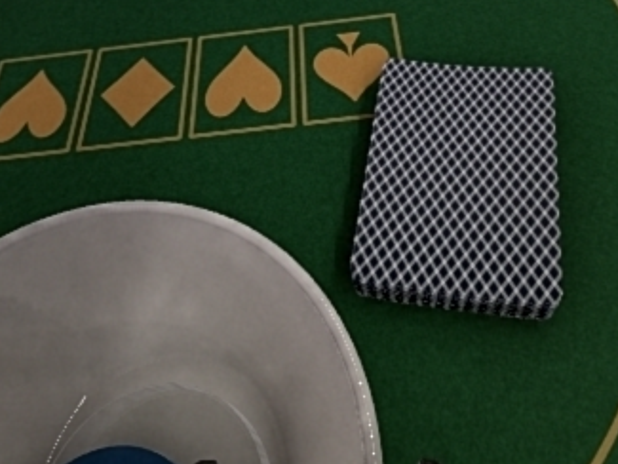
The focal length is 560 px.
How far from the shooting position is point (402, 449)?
0.541ft

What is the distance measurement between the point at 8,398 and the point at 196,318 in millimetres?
52

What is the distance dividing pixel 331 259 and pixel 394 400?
0.155 feet

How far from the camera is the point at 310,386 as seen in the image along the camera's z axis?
152mm

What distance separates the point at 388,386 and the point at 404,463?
20 mm

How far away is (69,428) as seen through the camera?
173 mm

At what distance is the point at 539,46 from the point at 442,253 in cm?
10.6

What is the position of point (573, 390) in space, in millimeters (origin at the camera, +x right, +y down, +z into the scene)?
(76, 44, 163)

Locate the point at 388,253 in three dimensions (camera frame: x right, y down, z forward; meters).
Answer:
(0.025, 0.006, 0.172)

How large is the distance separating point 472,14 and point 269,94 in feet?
0.308

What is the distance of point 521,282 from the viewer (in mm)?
162

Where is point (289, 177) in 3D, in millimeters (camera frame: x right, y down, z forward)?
(-6, -21, 205)

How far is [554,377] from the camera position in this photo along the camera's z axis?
0.165 meters

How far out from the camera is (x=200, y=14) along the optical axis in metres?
0.247

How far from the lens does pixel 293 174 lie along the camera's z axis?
205mm

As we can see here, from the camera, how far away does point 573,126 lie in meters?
0.196

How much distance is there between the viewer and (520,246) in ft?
0.545
